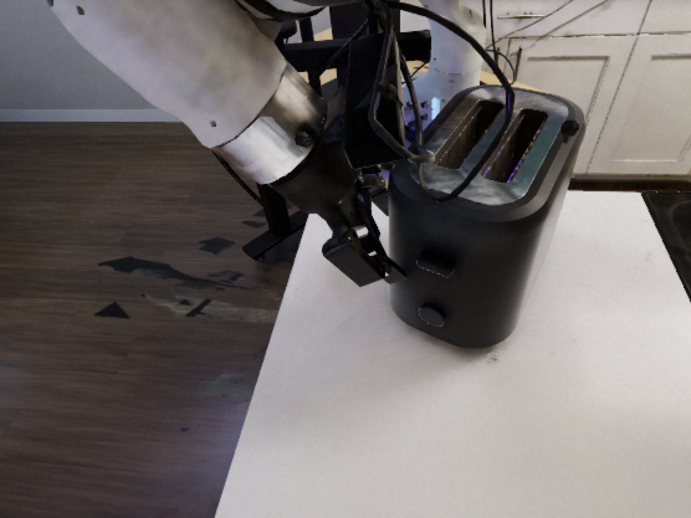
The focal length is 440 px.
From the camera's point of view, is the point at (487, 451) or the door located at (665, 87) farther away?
door located at (665, 87)
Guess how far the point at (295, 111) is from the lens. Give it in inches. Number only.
12
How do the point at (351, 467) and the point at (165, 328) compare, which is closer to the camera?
point at (351, 467)
